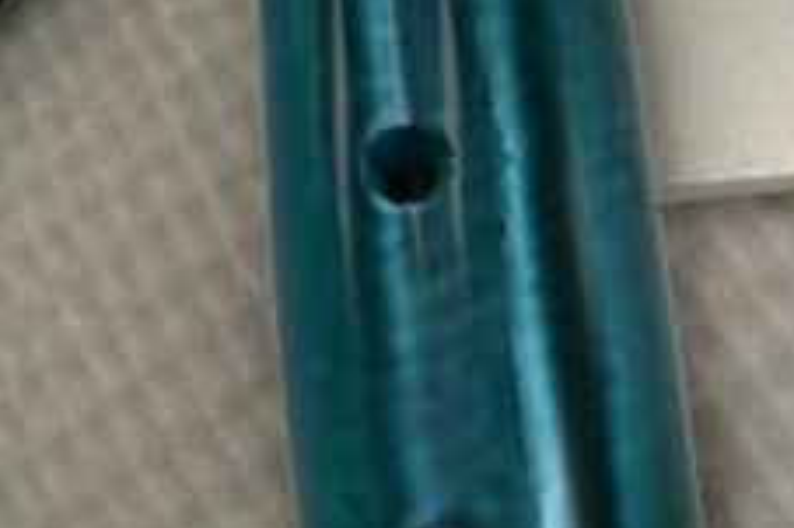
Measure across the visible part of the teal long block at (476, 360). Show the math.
Actual size ≈ 5.6 cm
Endpoints: (280, 385), (678, 335)
Size in the image = √((678 − 280)² + (385 − 335)²) = 401 px
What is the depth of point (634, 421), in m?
0.123
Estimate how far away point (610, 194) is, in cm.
12.8
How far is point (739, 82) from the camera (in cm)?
15.2
